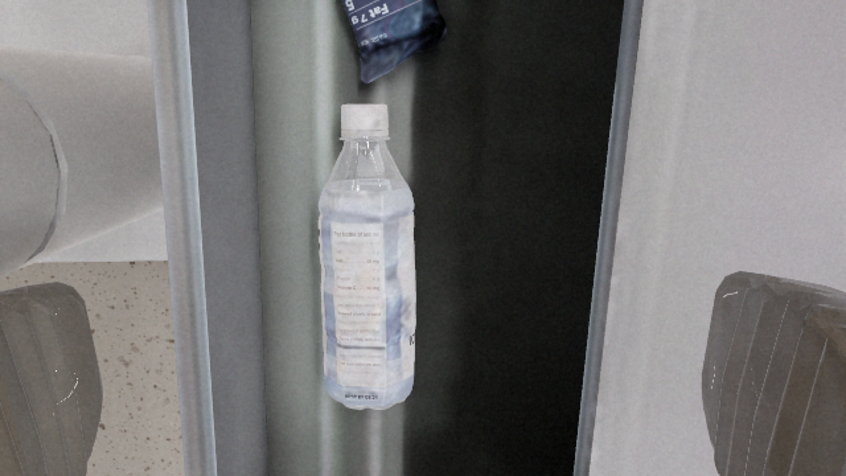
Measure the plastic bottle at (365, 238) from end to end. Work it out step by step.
Physical size ≈ 17.6 cm
Endpoints: (363, 137), (371, 408)
Size in the image = sqrt((371 - 363)^2 + (408 - 137)^2) = 271 px
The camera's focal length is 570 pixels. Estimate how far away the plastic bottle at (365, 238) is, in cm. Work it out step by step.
Depth = focal length * physical size / size in the image = 570 * 17.6 / 271 = 37.0 cm
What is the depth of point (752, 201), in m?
0.181
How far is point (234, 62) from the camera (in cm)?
34.6
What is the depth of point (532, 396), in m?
0.452
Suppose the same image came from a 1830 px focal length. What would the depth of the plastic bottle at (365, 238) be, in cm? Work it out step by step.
Depth = focal length * physical size / size in the image = 1830 * 17.6 / 271 = 118.8 cm
